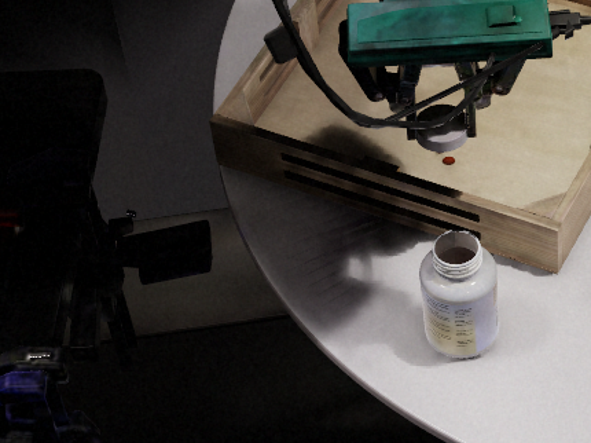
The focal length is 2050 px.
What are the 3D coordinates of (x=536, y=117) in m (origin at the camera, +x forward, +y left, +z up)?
(1.664, -0.196, 0.084)

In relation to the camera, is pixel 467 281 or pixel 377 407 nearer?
pixel 467 281

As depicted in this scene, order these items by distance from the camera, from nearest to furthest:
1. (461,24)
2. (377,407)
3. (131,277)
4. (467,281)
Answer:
(461,24) → (467,281) → (377,407) → (131,277)

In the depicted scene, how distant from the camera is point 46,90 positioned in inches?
71.13

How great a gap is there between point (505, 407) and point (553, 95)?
31.5 cm

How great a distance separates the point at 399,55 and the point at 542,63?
41.2 centimetres

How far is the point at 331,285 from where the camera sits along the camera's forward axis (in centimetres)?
157.3

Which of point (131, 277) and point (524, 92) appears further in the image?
point (131, 277)

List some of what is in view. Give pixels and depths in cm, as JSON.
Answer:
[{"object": "white bottle", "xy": [450, 295], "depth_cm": 145.9}]

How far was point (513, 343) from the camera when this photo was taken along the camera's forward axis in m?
1.518

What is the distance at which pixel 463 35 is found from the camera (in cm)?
131.0

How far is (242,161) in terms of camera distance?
5.411ft

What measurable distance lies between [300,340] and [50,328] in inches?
51.34

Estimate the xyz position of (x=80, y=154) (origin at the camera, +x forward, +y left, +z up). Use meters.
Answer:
(1.670, 0.174, 0.054)

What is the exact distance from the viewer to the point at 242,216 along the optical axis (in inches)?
64.17

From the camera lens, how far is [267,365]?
9.455 feet

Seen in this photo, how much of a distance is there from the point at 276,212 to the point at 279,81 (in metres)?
0.136

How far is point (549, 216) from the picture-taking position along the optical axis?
1.527 m
